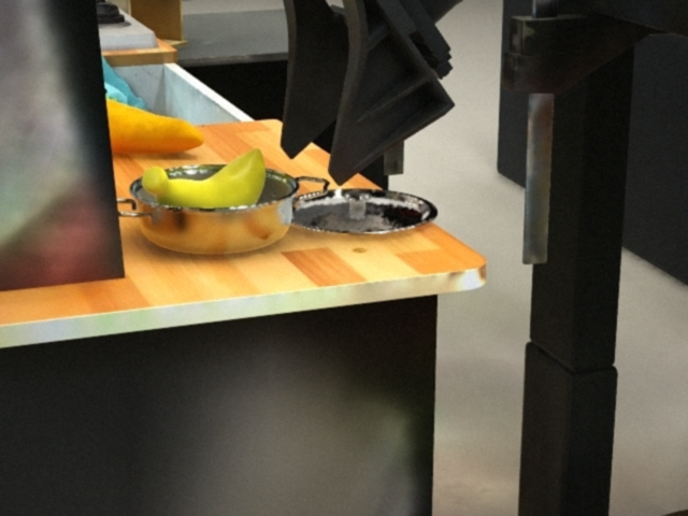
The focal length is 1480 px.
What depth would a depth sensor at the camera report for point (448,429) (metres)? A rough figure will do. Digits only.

2.0

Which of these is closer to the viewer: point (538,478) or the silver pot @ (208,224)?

silver pot @ (208,224)

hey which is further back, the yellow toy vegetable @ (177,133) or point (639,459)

point (639,459)

